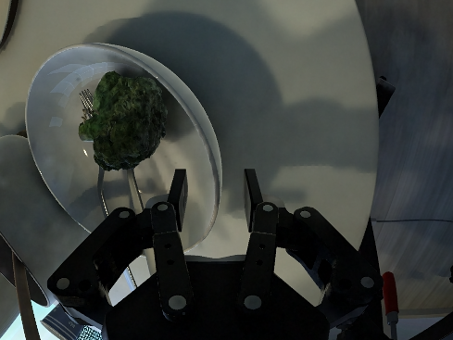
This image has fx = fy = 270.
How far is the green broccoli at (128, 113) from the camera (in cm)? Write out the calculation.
Physical size: about 6.1 cm
Opposite edges: (98, 164), (150, 78)
Size in the image = sqrt((150 - 98)^2 + (164 - 78)^2) = 100 px
Depth = focal length * physical size / size in the image = 270 * 6.1 / 100 = 16.5 cm
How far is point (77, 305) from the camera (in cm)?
8.5
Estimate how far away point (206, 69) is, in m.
0.184
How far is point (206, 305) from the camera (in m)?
0.086
